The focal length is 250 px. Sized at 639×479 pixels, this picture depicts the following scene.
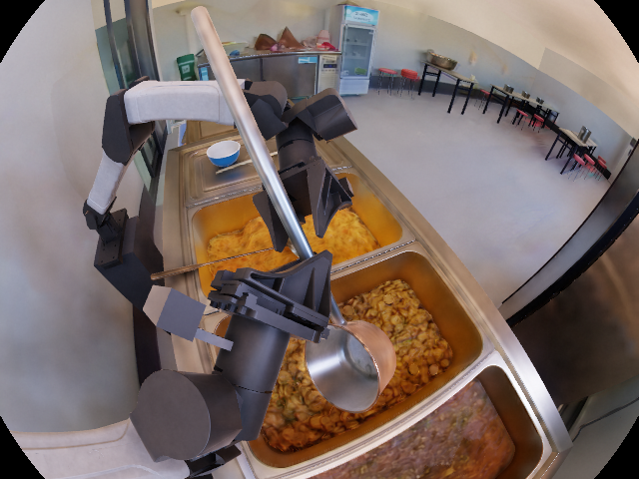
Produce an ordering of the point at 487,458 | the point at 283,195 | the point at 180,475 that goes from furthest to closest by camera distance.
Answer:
the point at 487,458, the point at 283,195, the point at 180,475

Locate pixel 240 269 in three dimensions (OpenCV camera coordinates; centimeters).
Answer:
(-6.2, 2.4, 18.8)

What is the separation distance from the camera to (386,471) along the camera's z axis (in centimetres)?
33.8

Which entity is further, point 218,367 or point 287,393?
point 287,393

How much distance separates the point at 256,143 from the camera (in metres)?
0.228

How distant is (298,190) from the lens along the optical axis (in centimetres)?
30.5

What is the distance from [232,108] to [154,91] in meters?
0.166

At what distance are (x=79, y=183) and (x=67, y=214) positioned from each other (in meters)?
0.184

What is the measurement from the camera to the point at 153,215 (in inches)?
63.49

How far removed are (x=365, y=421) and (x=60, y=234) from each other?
1.042 m

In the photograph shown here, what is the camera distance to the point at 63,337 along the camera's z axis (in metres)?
0.410

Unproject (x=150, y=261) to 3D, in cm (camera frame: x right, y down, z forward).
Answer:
(-49.8, 6.6, 62.2)

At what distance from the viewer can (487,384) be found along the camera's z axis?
0.428 metres

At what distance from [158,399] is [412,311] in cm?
59.5

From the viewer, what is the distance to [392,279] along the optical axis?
67.1 cm

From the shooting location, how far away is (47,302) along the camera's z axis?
0.386 meters

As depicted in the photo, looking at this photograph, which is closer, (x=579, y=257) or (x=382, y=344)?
(x=382, y=344)
